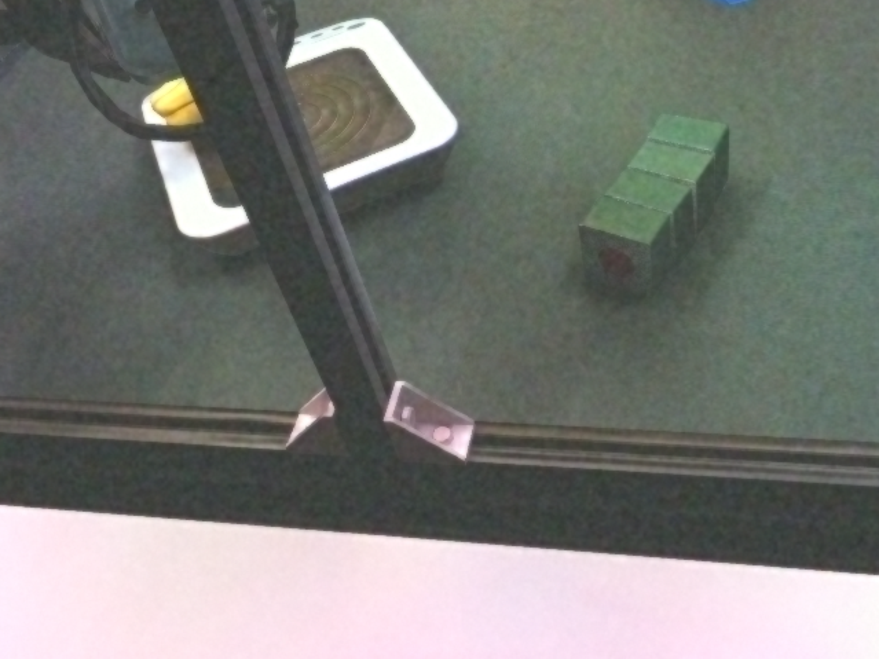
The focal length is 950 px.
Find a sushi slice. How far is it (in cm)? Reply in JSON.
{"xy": [647, 161], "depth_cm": 46.4}
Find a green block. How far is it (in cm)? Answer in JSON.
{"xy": [696, 136], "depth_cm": 47.1}
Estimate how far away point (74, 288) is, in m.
0.511
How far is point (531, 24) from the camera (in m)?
0.639
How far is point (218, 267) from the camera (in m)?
0.507
